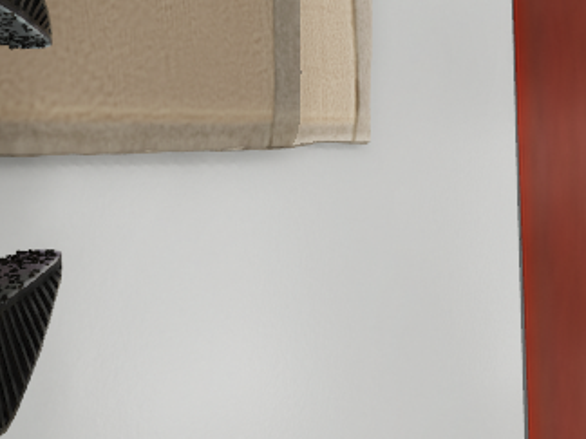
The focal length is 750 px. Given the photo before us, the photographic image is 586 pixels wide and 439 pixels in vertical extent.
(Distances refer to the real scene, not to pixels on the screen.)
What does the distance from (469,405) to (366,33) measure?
243 mm

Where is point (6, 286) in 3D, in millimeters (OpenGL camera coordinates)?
(-62, -15, -167)

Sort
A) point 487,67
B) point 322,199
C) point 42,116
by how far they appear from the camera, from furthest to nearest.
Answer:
1. point 487,67
2. point 322,199
3. point 42,116

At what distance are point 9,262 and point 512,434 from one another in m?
0.414

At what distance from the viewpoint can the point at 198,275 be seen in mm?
311

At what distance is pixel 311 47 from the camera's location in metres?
0.344

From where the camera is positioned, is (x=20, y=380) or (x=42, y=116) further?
(x=42, y=116)

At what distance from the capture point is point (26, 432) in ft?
0.860

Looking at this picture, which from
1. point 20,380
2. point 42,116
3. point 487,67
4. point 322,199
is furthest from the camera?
point 487,67

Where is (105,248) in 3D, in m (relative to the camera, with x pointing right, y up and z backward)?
(-0.068, -0.011, -0.279)

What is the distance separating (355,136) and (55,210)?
0.522ft

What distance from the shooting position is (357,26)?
14.31 inches

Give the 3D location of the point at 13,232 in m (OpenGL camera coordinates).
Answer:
(-0.093, -0.004, -0.254)

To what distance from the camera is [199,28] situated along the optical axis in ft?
0.961

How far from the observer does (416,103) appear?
0.412 metres

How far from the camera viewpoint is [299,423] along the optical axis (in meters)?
0.359

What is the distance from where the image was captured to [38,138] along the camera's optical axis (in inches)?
9.86

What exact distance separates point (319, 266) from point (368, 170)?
0.059 metres

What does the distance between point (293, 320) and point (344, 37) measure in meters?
0.137

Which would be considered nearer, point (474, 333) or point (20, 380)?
point (20, 380)

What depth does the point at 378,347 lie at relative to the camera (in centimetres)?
40.0

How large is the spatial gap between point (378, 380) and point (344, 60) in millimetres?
169

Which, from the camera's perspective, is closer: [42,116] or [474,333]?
[42,116]
